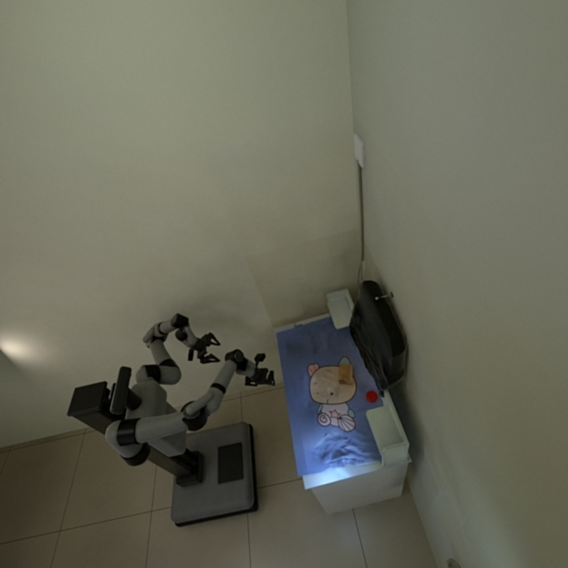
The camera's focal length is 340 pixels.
- how far away is the point at 66,556 from the camera in this shot
- Approx. 2.03 m.
- how far away is the point at 420,401 from the camera in this shot
- Approx. 1.23 m.
- how far away is the point at 145,306 from the camera in this shot
- Approx. 1.72 m.
